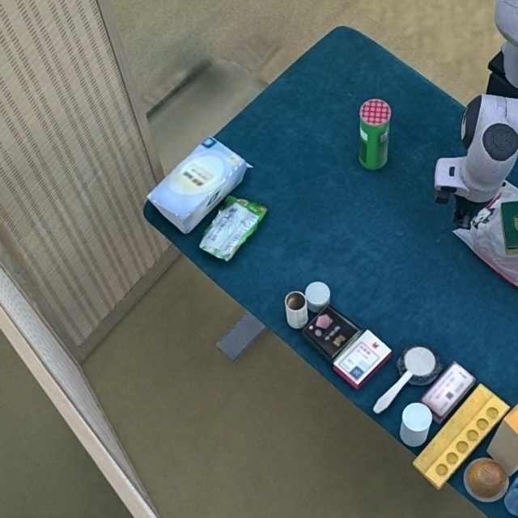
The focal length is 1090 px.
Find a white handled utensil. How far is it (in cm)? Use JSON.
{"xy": [423, 368], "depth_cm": 225.1}
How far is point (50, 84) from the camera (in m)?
2.18
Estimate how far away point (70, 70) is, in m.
2.21
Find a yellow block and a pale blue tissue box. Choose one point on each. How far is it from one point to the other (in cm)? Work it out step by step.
Yellow block: at (450, 443), depth ≈ 220.0 cm
Pale blue tissue box: at (192, 183), depth ≈ 237.3 cm
Gap in the image plane ≈ 75.7 cm
Depth gap = 237.3 - 220.0 = 17.3 cm
Distance = √(gap in the image plane² + depth gap²) = √(75.7² + 17.3²) = 77.7 cm
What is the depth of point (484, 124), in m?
2.04
